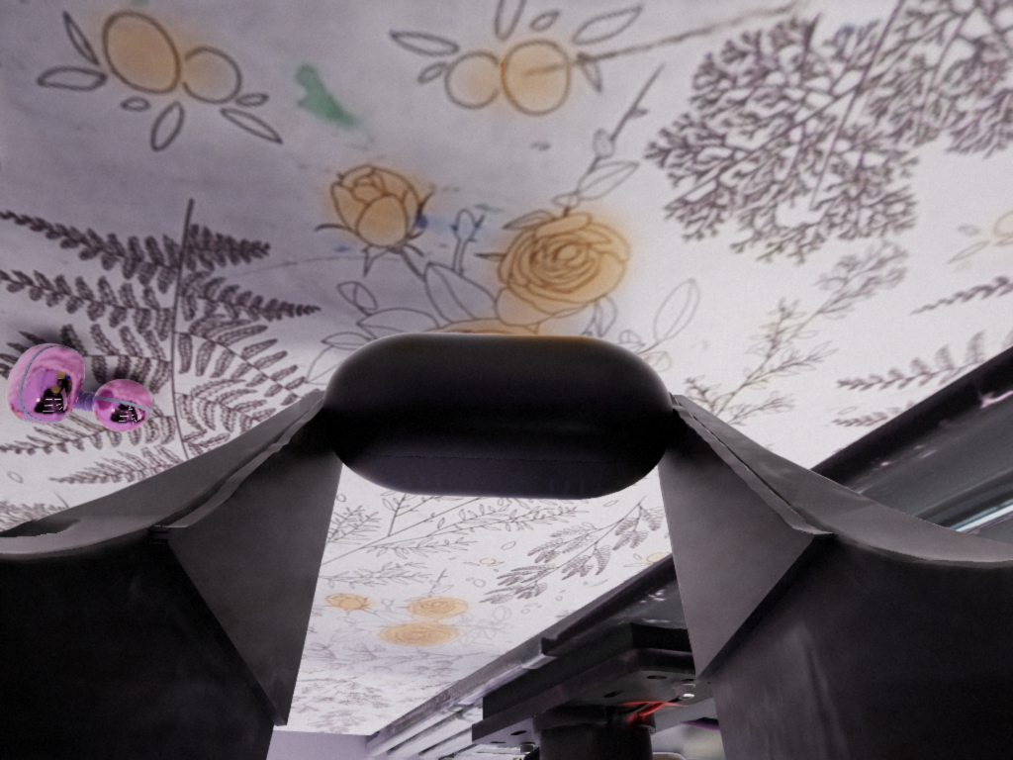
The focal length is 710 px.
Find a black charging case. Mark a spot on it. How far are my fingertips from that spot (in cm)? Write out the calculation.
Where the fingertips would meet: at (497, 385), depth ~ 14.5 cm
Black charging case: at (451, 414), depth ~ 12.4 cm
Forward = object depth - fingertip depth = 12.4 - 14.5 = -2.1 cm
Right of the fingertips ~ -0.8 cm
Down from the fingertips ~ 0.5 cm
Total distance = sqrt(forward**2 + right**2 + down**2) = sqrt((-2.1)**2 + (-0.8)**2 + 0.5**2) = 2.3 cm
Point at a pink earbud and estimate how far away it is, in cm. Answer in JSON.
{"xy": [34, 386], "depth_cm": 15.3}
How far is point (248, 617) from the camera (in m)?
0.10
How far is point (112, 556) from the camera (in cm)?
7.0
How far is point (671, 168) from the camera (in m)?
0.13
